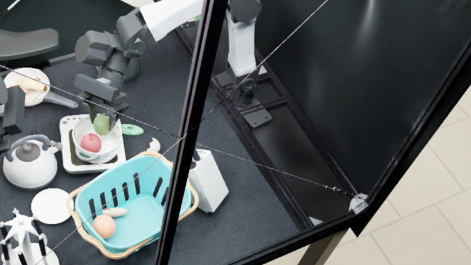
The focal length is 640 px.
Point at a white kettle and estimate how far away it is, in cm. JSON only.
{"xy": [44, 165], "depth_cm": 150.4}
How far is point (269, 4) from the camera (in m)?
1.73
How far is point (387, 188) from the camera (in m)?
1.55
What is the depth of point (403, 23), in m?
1.30
